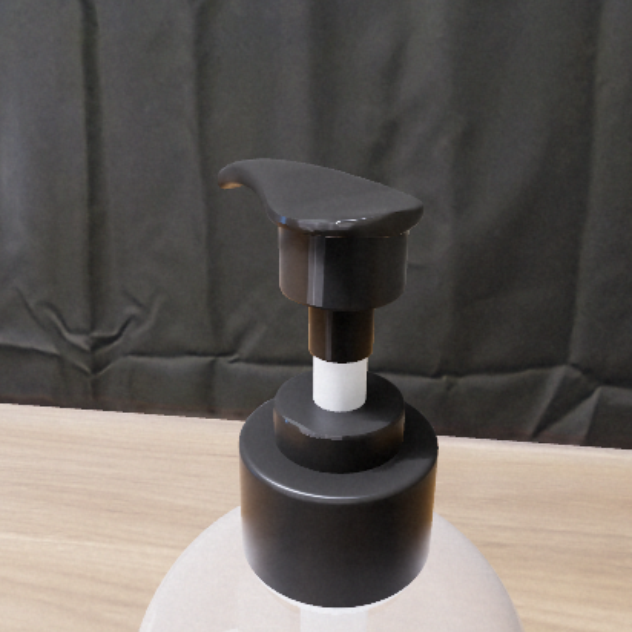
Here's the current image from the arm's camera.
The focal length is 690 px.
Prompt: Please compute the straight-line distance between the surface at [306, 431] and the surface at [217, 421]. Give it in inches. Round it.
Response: About 20 inches.

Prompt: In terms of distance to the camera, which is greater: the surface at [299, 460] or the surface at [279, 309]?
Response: The surface at [279, 309].

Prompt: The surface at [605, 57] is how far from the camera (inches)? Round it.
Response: About 19 inches.

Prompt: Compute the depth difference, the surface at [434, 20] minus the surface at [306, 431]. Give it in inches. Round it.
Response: About 15 inches.

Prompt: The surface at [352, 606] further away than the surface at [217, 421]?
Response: No.

